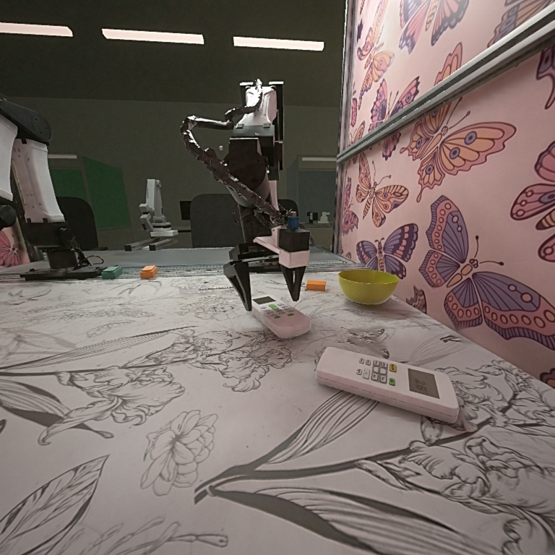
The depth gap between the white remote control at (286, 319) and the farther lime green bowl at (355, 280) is 0.163 meters.
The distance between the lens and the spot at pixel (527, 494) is 0.147 meters.
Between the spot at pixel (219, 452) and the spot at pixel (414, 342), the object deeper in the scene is the spot at pixel (414, 342).
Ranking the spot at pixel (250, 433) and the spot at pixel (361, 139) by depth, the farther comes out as the spot at pixel (361, 139).
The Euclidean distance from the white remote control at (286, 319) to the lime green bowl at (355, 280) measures 0.233 meters.
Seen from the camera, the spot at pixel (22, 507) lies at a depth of 0.144 meters.
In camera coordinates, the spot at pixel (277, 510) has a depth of 0.141 meters.
